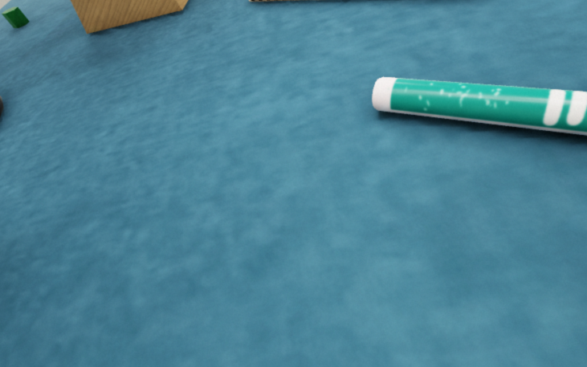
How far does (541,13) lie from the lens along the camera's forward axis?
212mm

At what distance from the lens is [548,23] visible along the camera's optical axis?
0.668 feet

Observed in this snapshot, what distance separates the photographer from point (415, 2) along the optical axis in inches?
10.30

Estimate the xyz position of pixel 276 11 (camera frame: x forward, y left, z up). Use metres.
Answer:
(0.315, 0.014, 0.153)

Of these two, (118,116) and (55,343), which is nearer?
(55,343)

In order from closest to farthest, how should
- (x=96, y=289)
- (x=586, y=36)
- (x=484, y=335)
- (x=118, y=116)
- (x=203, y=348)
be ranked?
(x=484, y=335), (x=203, y=348), (x=96, y=289), (x=586, y=36), (x=118, y=116)

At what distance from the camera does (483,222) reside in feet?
0.43

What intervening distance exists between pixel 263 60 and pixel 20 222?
0.602 ft

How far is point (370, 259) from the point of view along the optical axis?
0.436ft

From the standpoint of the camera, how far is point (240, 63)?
10.51 inches

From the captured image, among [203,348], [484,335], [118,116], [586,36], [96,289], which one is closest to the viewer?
[484,335]

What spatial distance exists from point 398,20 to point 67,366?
27.3 centimetres

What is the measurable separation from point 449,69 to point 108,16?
357 millimetres

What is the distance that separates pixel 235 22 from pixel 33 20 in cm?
36.6

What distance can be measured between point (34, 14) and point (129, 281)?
0.56 m

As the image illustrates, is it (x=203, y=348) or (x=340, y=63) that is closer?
(x=203, y=348)

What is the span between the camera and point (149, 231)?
173mm

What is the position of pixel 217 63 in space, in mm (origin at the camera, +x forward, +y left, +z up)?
(276, 59, 94)

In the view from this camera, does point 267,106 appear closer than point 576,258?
No

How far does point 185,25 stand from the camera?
34.7 centimetres

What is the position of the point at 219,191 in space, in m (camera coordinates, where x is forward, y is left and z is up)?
(0.179, 0.037, -0.004)

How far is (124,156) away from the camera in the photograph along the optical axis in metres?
0.22

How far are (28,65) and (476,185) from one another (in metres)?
0.45
